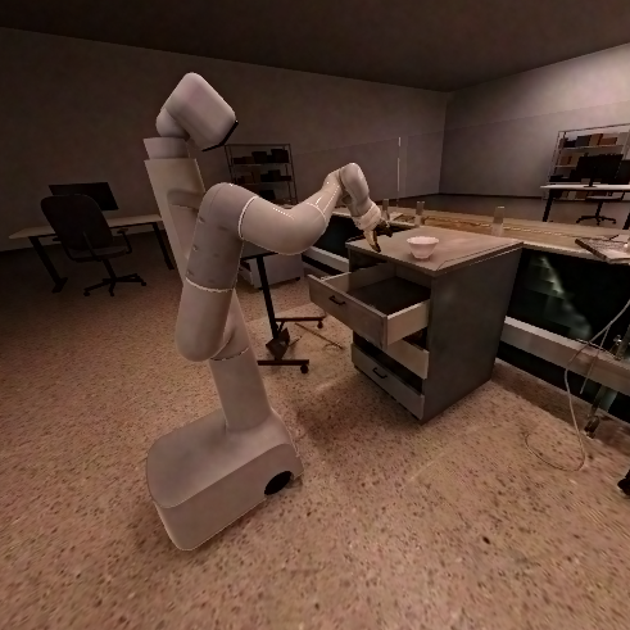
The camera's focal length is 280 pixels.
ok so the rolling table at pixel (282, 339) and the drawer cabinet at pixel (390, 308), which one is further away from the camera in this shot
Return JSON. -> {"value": "rolling table"}
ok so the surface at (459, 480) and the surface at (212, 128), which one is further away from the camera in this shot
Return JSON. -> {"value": "surface at (459, 480)"}
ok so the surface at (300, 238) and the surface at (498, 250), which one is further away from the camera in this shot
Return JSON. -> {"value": "surface at (498, 250)"}
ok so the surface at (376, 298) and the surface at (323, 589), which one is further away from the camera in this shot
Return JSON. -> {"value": "surface at (376, 298)"}
